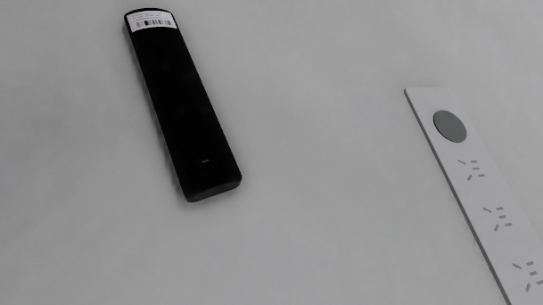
The white socket strip seen at (483, 189) sits 21.9 centimetres from the camera.
As far as I can tell, the black remote control seen at (209, 152) is 15.9 centimetres from the camera.
In this image, pixel (530, 160) is behind pixel (266, 131) by roughly 6.4 centimetres.
As far as I can tell, pixel (134, 131) is 16.6 centimetres from the camera.
The distance between the camera and pixel (21, 110) comes out to 15.4 centimetres.
The distance from the camera to pixel (27, 156) is 14.4 centimetres.
